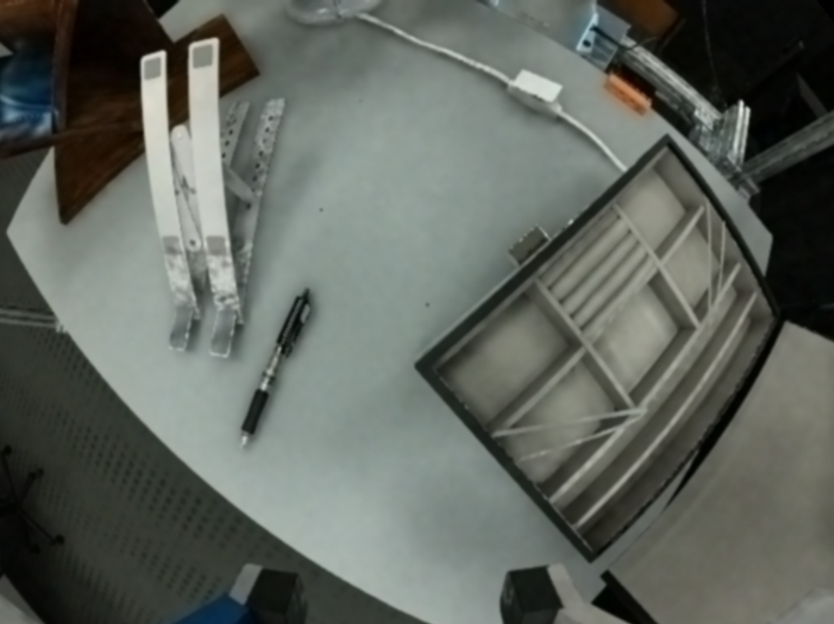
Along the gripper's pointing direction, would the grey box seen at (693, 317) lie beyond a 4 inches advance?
yes
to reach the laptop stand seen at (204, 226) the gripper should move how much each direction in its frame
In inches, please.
5.9 left, 4.8 up, 7.2 forward
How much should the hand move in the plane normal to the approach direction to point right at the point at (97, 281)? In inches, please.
13.0 left, 3.6 up
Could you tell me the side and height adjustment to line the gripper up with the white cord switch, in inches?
4.8 right, 10.4 up
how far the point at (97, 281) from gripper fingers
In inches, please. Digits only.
16.4
